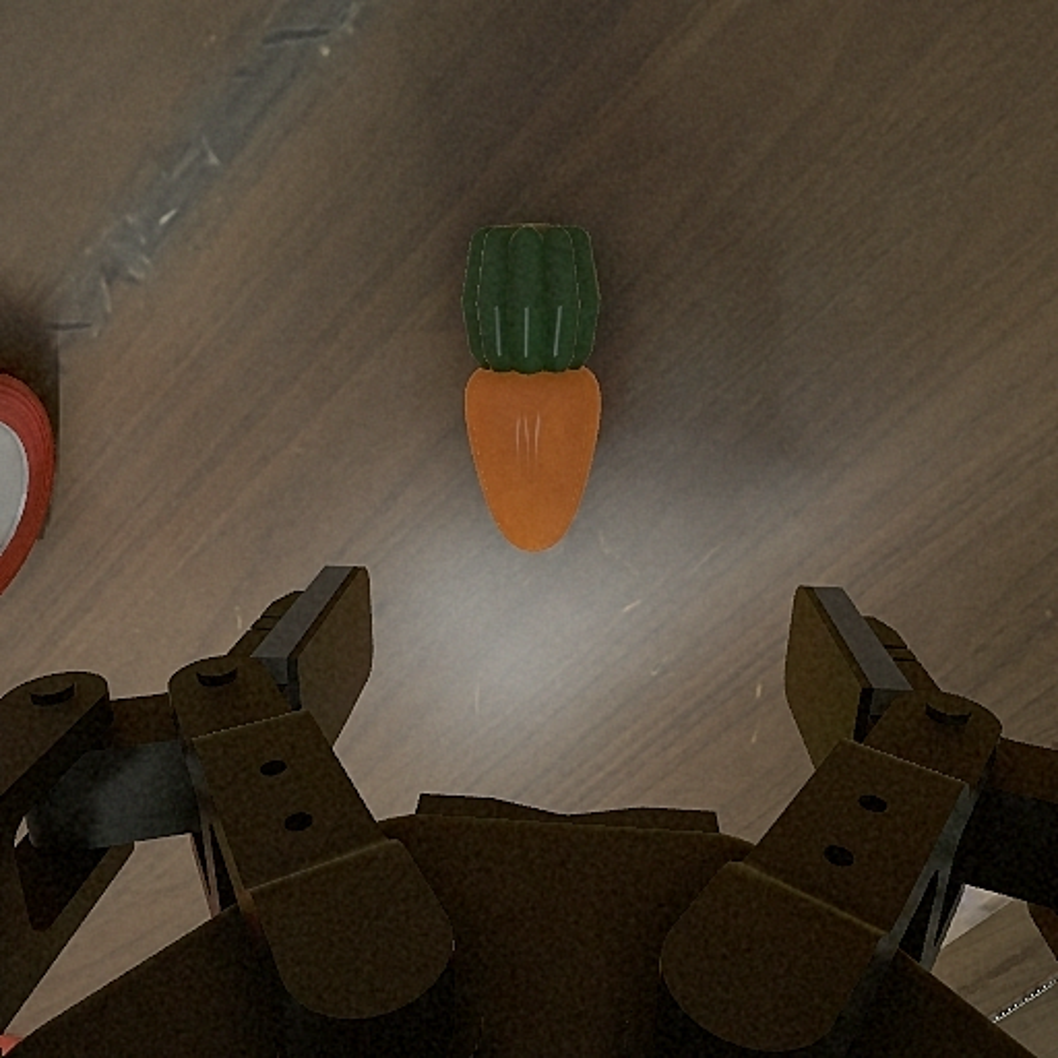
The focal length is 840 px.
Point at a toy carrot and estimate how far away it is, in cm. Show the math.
Position in the image: (548, 457)
Opposite edges: (528, 223), (534, 551)
Size in pixels = sqrt((534 - 528)^2 + (551 - 223)^2) = 328 px
True size ≈ 9.1 cm
Depth = focal length * true size / size in pixels = 840 * 9.1 / 328 = 23.3 cm
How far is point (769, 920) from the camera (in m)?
0.061
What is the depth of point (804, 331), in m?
0.250
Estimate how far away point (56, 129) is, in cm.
25.1
